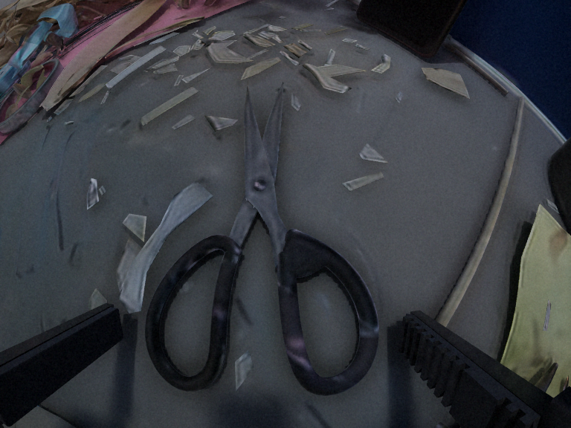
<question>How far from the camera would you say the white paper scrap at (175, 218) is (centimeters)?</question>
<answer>9.5 cm.</answer>
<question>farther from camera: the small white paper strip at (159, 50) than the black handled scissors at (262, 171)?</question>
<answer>Yep.</answer>
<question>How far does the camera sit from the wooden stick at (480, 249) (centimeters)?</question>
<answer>8.7 cm.</answer>
